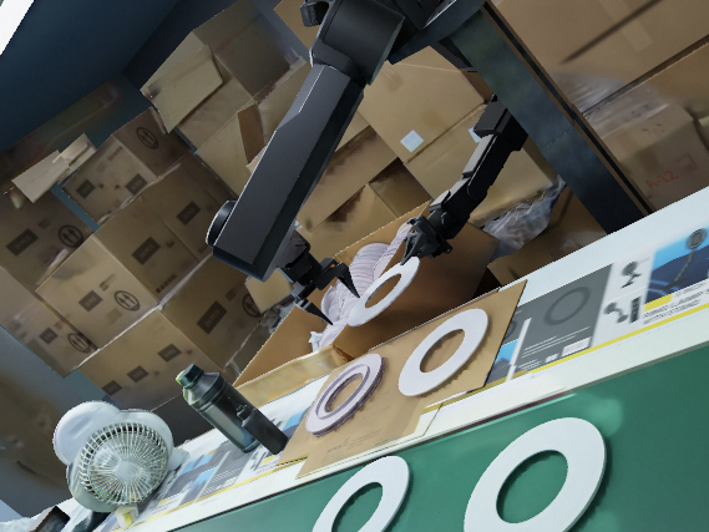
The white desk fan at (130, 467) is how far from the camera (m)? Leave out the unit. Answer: 1.83
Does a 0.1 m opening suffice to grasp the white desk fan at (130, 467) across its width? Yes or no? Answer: no
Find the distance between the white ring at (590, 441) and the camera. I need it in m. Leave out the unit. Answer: 0.86
